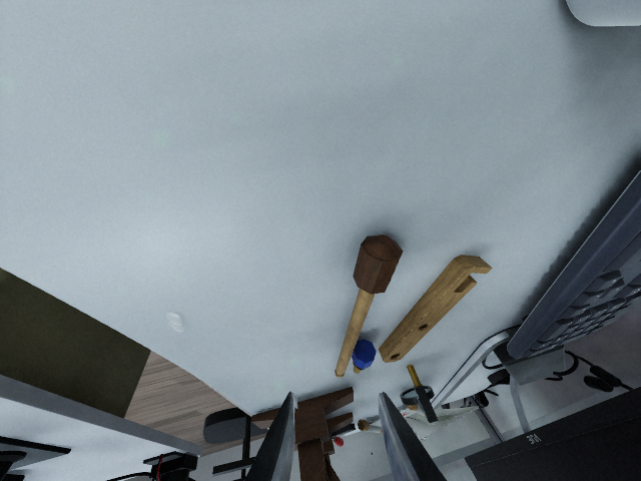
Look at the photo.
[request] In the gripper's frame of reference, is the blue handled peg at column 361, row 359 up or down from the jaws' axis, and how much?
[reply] 56 mm down
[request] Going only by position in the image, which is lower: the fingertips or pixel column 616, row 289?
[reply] The fingertips
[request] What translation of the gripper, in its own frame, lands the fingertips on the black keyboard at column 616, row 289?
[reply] 230 mm right, then 1 mm up, then 79 mm forward
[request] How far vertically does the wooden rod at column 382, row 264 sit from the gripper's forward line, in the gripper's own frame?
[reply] 55 mm up
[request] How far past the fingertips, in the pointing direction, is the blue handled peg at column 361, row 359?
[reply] 60 mm
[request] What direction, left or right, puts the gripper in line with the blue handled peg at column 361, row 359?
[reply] Right
